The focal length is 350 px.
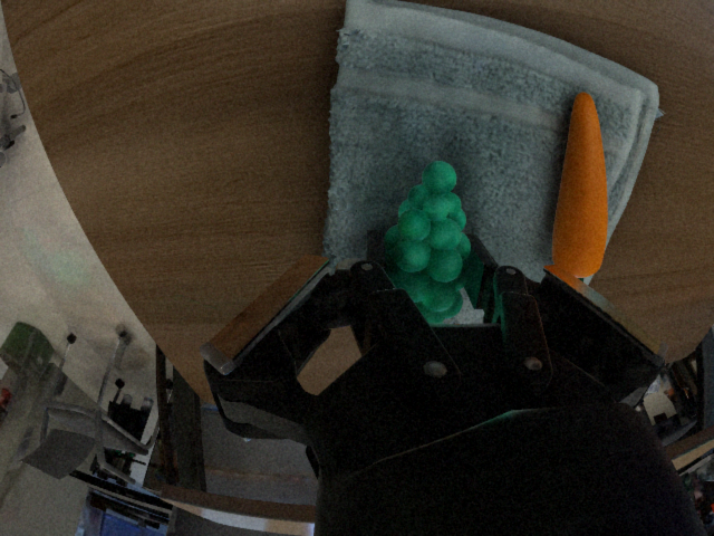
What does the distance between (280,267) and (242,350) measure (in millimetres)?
144

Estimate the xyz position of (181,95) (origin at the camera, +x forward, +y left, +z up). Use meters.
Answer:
(0.147, 0.090, 0.088)

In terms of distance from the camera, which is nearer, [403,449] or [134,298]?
[403,449]

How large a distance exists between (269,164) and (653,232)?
26.6 centimetres

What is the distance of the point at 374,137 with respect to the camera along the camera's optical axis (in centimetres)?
14.3

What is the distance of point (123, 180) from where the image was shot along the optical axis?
0.18m

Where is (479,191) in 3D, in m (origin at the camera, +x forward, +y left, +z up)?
(0.156, -0.058, 0.036)

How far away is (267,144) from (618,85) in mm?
183

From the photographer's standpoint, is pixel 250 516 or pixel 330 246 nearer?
pixel 330 246

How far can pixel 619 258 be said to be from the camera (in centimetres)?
20.7

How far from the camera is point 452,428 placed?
0.07 metres

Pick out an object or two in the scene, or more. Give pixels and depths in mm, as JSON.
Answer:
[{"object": "orange toy carrot", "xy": [572, 214], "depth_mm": 143}]

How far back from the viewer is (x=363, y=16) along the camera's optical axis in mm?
106

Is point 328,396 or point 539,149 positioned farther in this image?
point 539,149

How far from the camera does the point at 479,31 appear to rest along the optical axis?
0.349 ft

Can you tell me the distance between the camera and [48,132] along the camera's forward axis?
0.496ft

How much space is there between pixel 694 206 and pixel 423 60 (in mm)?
238

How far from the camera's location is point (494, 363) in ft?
0.28
